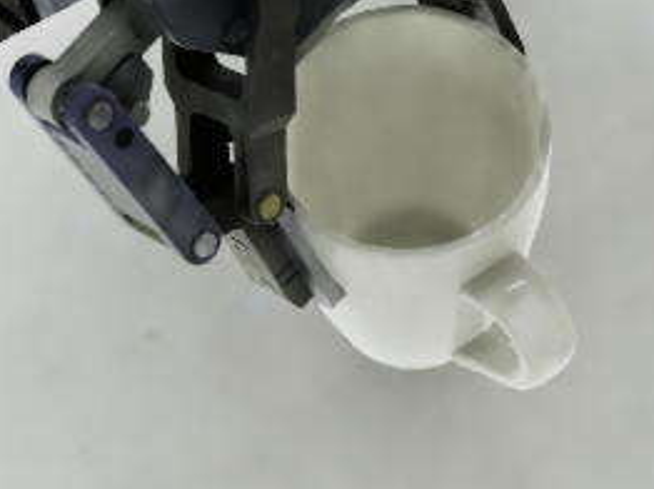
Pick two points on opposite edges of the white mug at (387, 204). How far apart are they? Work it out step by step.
Real size ≈ 6.1 cm
Endpoints: (294, 215), (546, 187)
Apparent size = √((546 − 294)² + (215 − 187)²) = 254 px
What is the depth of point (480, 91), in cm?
55.3
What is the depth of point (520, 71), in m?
0.525
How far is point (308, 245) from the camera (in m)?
0.512
